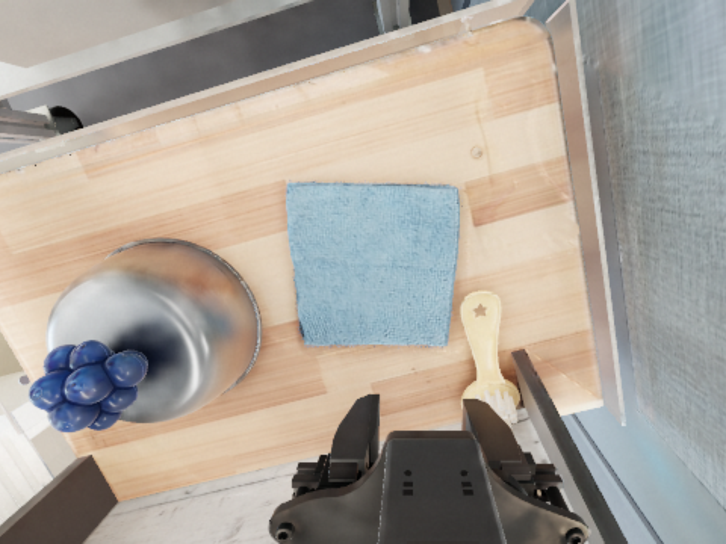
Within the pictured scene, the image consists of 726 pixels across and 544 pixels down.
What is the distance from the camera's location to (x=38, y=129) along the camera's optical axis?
68.3 cm

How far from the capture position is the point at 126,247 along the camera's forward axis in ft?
0.87

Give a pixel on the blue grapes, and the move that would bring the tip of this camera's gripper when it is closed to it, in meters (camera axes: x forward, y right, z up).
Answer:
[96, 380], offset (0.012, -0.151, 0.022)

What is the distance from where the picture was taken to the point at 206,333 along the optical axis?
0.23 meters

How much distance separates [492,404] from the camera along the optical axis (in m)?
0.24

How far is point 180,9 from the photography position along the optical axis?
0.52 metres

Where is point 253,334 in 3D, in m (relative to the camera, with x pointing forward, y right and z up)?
(0.266, -0.071, -0.042)

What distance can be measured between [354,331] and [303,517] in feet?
0.46

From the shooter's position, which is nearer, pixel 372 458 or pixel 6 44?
pixel 372 458

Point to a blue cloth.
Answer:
[351,248]

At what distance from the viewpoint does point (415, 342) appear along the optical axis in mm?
254

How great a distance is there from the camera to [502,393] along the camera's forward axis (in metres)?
0.25

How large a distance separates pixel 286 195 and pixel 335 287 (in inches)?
2.54

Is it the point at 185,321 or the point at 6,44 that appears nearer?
the point at 185,321

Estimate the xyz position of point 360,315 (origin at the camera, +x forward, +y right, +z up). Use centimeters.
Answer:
(25.6, 0.0, -2.8)

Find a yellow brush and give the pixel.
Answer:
[478,340]

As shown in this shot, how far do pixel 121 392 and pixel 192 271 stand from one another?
0.235ft

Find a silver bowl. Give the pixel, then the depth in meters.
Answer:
(188, 318), 0.225 meters

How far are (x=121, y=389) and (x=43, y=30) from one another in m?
0.51

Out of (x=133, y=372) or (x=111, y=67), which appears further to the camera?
(x=111, y=67)

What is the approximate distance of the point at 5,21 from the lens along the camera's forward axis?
0.47 meters
